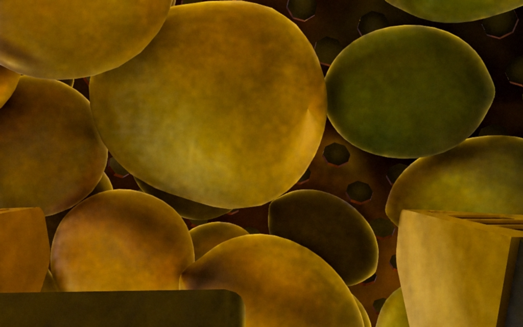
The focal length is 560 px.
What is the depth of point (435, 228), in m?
0.103
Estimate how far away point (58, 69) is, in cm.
12.8
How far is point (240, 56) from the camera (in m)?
0.149
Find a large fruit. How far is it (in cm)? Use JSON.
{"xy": [265, 101], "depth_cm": 15.1}
